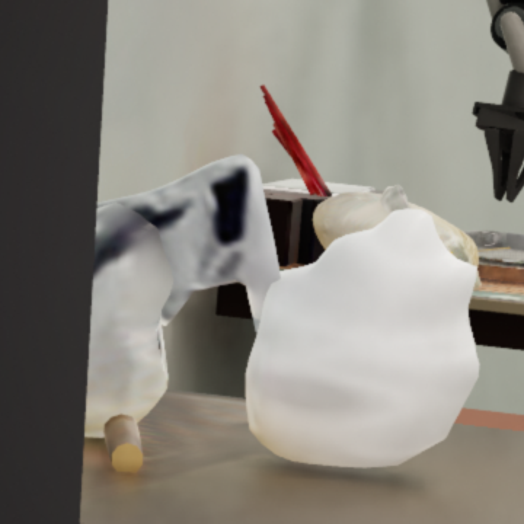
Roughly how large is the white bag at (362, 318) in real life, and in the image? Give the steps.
Real span ≈ 16.0 cm
Opposite edges: (362, 231), (362, 467)
Span in pixels = 467 - 231 = 236 px
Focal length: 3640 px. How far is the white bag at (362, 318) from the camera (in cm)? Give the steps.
Distance = focal length × real span / span in pixels = 3640 × 16.0 / 236 = 246.8 cm
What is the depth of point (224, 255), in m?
2.469
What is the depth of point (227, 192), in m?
2.448
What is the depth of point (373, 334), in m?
2.406
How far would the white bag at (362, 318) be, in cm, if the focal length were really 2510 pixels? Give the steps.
Distance = focal length × real span / span in pixels = 2510 × 16.0 / 236 = 170.2 cm
